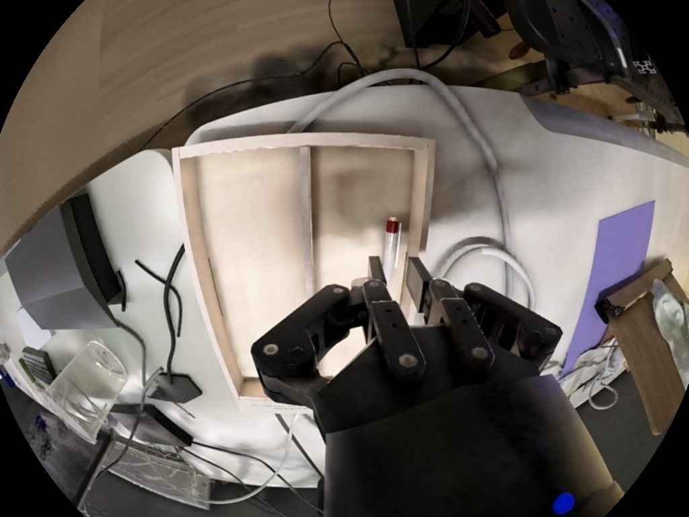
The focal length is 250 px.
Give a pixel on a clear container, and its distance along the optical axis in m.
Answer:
(103, 382), 0.212 m

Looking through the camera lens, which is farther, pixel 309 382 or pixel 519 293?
pixel 519 293

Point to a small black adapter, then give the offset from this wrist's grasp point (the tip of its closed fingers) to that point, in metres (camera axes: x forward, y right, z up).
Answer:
(163,389), offset (0.106, -0.307, -0.191)

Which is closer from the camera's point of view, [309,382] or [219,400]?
[309,382]

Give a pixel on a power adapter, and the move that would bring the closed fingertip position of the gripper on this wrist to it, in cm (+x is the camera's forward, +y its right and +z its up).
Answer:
[158,426], offset (12.8, -37.5, -30.0)

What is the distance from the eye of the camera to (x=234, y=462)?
0.393m

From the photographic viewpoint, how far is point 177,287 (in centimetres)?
21.9

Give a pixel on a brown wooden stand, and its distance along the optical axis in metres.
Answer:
(622, 310), 0.223 metres

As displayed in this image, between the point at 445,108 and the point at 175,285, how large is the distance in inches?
11.80

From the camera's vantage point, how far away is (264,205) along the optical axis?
0.606 feet

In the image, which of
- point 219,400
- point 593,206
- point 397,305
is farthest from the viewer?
point 219,400

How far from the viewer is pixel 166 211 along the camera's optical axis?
0.189 m

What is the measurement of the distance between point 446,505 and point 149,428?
1.861ft

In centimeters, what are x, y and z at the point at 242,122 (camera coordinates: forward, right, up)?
(16.7, -8.0, 10.6)

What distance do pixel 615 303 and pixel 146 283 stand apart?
25.73 inches

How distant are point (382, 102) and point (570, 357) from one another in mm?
510

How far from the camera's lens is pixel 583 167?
0.186m

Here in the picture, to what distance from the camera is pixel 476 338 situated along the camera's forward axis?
0.258ft

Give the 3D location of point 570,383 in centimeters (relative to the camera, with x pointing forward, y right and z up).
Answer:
(35.3, 50.8, -28.0)

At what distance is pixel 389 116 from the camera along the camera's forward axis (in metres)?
0.171

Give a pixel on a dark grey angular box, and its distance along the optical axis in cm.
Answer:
(60,270), 14.6 cm

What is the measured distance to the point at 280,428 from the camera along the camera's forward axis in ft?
1.053

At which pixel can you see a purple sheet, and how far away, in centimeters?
[609,265], 24.1 centimeters
